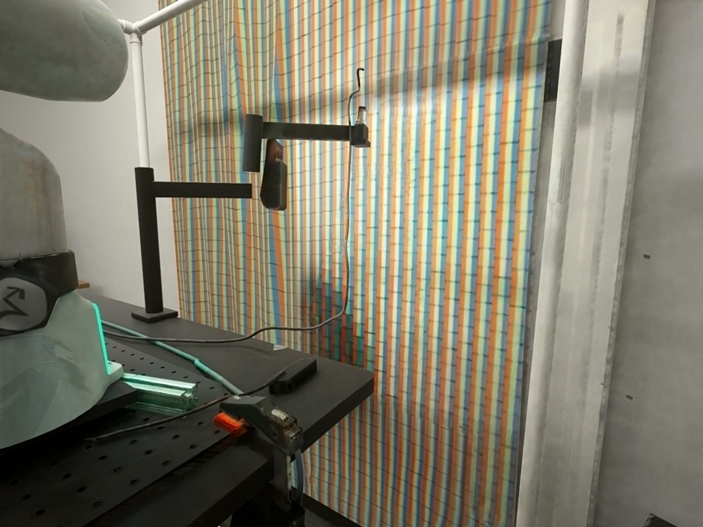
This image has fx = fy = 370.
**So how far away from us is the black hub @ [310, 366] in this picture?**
19.1 in

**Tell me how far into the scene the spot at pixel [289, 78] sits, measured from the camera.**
48.8 in

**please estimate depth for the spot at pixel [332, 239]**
47.9 in

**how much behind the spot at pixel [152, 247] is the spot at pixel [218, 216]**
32.9 in

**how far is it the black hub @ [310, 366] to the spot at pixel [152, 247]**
16.9 in

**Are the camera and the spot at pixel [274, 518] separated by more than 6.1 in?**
Yes

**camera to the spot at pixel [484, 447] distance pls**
39.6 in

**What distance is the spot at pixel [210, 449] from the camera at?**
13.0 in

